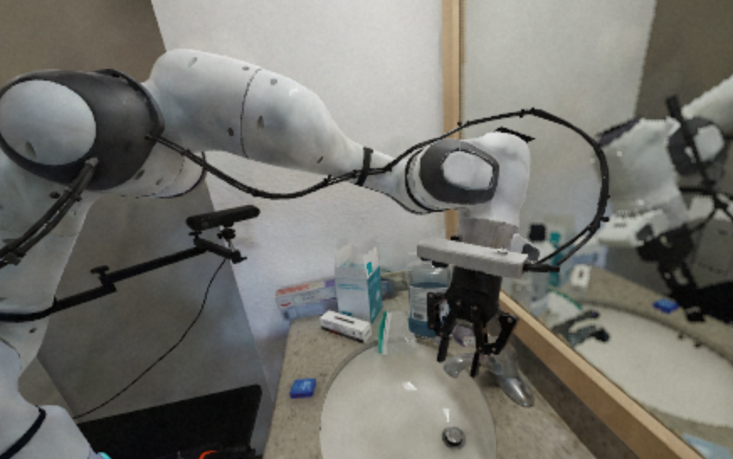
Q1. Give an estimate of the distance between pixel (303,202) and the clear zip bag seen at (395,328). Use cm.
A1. approximately 47.4 cm

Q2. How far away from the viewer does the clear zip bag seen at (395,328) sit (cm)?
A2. approximately 78.6 cm

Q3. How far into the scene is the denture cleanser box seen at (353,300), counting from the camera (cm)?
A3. approximately 81.8 cm

